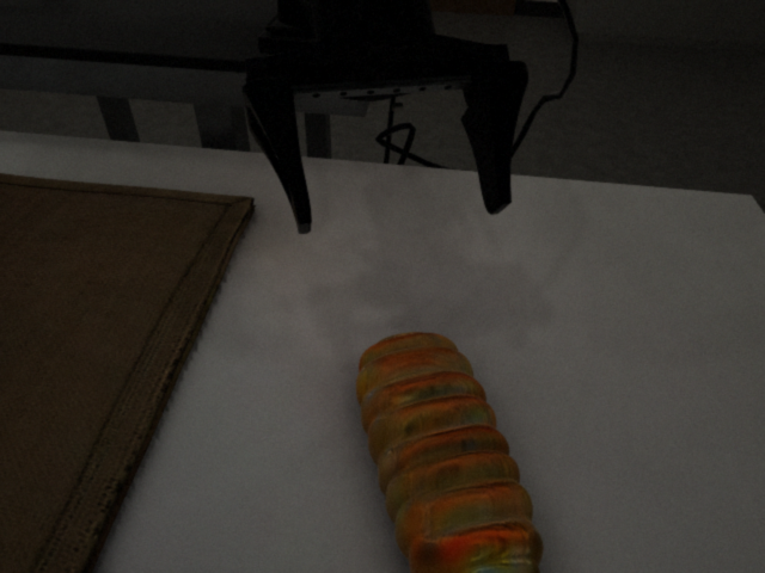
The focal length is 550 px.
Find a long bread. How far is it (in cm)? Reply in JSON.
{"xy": [453, 521], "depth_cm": 22.8}
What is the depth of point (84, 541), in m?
0.24
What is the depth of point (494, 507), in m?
0.23
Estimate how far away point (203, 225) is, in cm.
43.0
